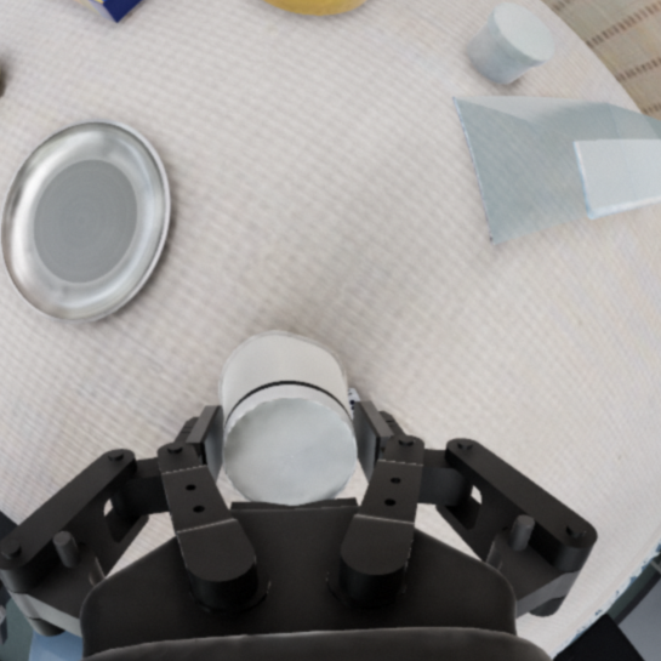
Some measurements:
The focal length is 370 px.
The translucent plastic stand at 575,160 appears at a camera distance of 13 cm.
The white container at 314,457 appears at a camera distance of 13 cm.
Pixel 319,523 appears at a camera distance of 7 cm.
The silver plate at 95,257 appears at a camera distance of 20 cm.
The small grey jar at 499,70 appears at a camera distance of 20 cm.
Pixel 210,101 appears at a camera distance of 20 cm.
